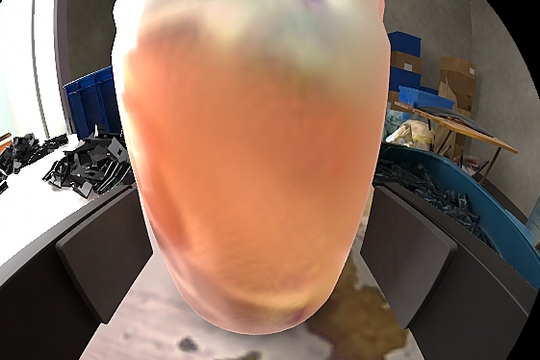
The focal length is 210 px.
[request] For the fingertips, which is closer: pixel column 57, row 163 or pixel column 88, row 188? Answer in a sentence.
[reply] The hand is nearer to either pixel column 57, row 163 or pixel column 88, row 188, and that one is pixel column 88, row 188.
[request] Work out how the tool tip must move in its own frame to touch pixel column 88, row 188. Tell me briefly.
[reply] Shift 16.0 cm left, 2.2 cm down and 8.9 cm forward.
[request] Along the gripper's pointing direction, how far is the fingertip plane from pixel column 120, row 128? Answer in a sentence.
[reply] The fingertips would draw even with pixel column 120, row 128 after a forward move of 23.0 cm.
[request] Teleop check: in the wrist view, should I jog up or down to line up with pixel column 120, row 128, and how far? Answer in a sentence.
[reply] In gripper coordinates, the vertical delta from the gripper's pointing axis to pixel column 120, row 128 is 2.6 cm up.
